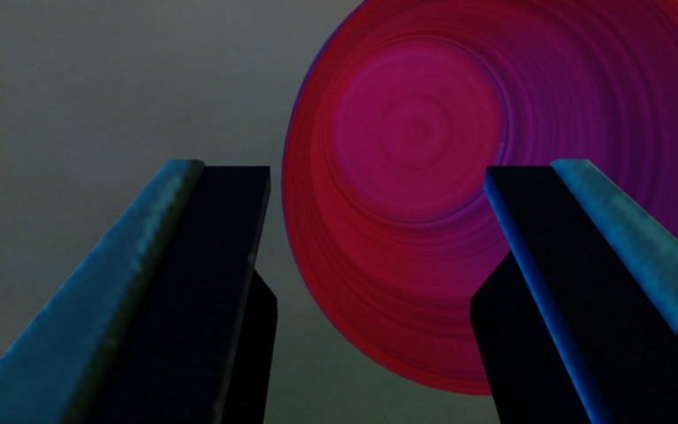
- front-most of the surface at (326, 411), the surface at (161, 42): The surface at (161, 42).
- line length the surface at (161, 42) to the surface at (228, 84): 0.023 m.
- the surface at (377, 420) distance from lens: 0.231 m.
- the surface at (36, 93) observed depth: 0.195 m.
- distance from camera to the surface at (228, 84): 0.200 m.
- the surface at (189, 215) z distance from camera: 0.063 m.
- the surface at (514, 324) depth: 0.071 m.
